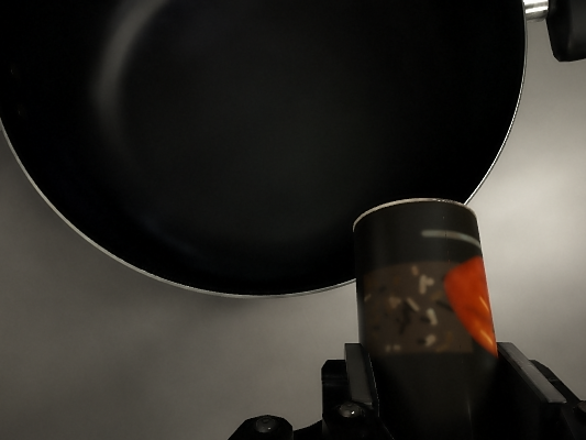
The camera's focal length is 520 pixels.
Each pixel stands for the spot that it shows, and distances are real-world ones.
Question: Please give distance of the spot at (164, 294) from the spot at (454, 270).
Answer: 9 inches

Question: Depth reading at the spot at (282, 122)?
Answer: 13 inches

Question: between the spot at (568, 407) and the spot at (479, 363) which is further from camera
Answer: the spot at (479, 363)

Question: how far is it the spot at (479, 363) to the spot at (269, 322)
Answer: 8 inches

Question: What's the distance from my viewpoint to the spot at (269, 322)?
Answer: 13 inches

Question: Estimate the distance from the camera to the spot at (164, 294).
Answer: 13 inches

Question: If I'm looking through this camera, how far away is the spot at (179, 331)?
Answer: 13 inches

